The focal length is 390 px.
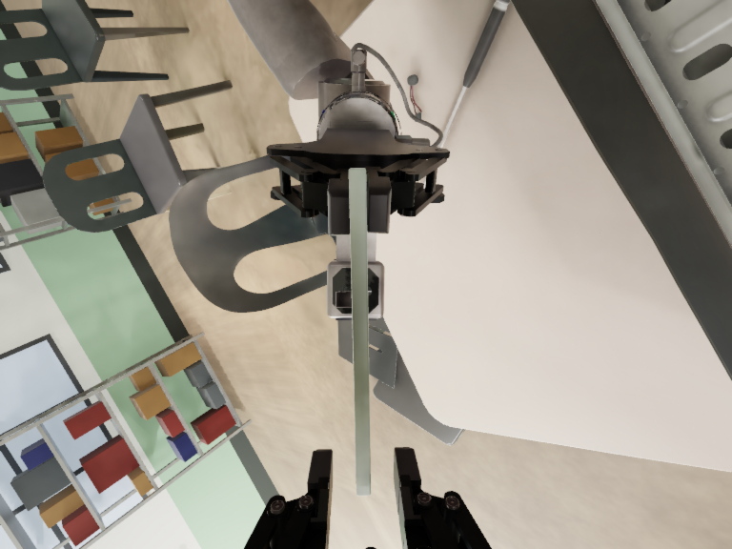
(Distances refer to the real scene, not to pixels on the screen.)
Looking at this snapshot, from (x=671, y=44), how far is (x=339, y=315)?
0.254 meters

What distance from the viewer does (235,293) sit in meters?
1.031

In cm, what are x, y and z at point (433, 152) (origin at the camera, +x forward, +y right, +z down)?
(19.0, 3.3, -6.0)

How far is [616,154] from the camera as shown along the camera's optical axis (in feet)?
0.674

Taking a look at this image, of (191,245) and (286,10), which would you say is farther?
(191,245)

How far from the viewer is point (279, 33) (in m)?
0.337

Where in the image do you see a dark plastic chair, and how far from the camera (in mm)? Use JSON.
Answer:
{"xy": [214, 281], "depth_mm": 1015}

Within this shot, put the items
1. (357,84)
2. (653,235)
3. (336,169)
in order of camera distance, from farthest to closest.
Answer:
(357,84)
(653,235)
(336,169)

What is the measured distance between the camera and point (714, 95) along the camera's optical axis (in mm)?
180

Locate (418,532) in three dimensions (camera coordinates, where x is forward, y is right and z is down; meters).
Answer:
(0.131, 0.018, 0.086)

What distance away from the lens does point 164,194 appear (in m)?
1.861

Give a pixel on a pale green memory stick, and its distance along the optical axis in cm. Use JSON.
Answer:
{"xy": [361, 440], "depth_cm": 15.3}

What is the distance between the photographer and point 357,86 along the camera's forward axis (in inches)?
10.97

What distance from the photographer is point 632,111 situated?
0.632ft

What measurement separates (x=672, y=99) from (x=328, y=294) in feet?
0.792

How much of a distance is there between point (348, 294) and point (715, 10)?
0.271m

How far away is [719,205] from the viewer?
18.5 centimetres

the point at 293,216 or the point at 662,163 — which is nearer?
the point at 662,163

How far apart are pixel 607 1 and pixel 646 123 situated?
0.059 m
